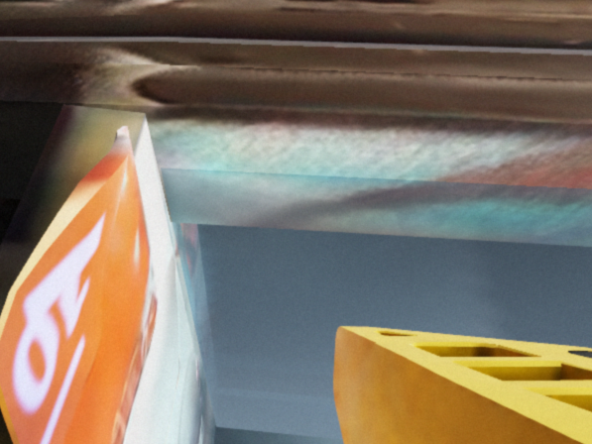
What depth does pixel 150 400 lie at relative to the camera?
156mm

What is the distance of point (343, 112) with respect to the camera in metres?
0.129

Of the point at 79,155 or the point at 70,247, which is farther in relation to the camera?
the point at 79,155

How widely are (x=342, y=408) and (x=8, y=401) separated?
52 millimetres

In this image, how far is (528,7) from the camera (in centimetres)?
18.2

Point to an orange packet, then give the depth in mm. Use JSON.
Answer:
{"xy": [76, 286], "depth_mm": 72}

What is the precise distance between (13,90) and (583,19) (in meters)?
0.195

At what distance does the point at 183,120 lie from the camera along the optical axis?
0.419ft

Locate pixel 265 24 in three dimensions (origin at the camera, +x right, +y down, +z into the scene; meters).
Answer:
(-0.012, -0.072, 0.163)

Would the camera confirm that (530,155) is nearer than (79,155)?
No

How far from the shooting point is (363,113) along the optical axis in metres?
0.130

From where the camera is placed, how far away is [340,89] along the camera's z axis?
0.136 meters

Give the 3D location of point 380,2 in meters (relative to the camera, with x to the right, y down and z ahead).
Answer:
(0.030, -0.083, 0.177)

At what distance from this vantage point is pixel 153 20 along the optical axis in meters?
0.160

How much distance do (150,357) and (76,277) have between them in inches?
3.54

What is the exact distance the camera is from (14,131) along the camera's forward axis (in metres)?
0.135

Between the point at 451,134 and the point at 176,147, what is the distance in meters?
0.080
